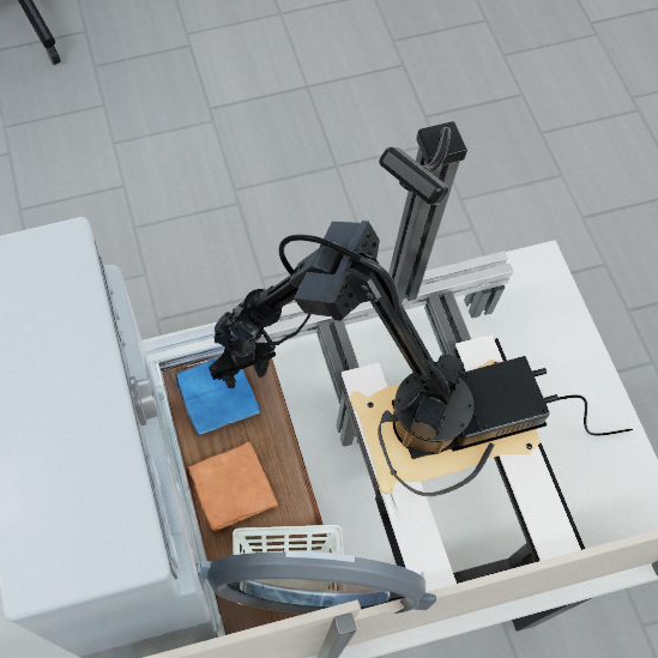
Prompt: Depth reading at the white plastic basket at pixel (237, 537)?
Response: 1.1m

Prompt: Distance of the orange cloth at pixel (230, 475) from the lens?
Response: 1.2m

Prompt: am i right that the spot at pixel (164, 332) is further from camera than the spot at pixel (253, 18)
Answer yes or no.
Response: No

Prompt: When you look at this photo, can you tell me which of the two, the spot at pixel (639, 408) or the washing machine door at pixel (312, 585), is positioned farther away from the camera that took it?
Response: The spot at pixel (639, 408)

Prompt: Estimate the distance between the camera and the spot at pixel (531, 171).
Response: 2.6m

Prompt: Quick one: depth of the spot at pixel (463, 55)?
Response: 2.8m

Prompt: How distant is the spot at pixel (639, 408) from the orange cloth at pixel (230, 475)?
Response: 1.4m

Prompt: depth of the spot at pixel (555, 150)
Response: 2.6m

